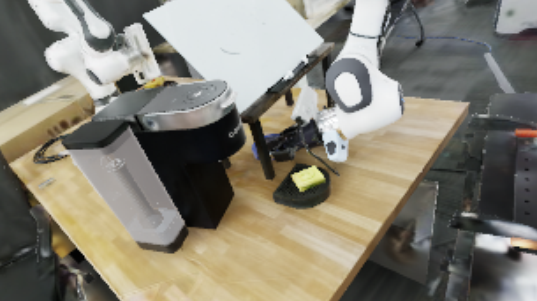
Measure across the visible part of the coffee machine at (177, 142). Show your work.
Physical span ~ 32.4 cm
Edges: (158, 88), (208, 228)
Span in pixels = sqrt((208 - 158)**2 + (228 - 88)**2) = 149 px
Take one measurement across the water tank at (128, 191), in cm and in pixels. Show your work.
Physical span ~ 12.2 cm
Edges: (107, 204), (156, 174)
Span in pixels = sqrt((156 - 107)**2 + (204 - 174)**2) = 57 px
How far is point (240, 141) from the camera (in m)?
0.587
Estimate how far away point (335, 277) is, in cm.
55.3
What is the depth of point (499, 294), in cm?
39.4
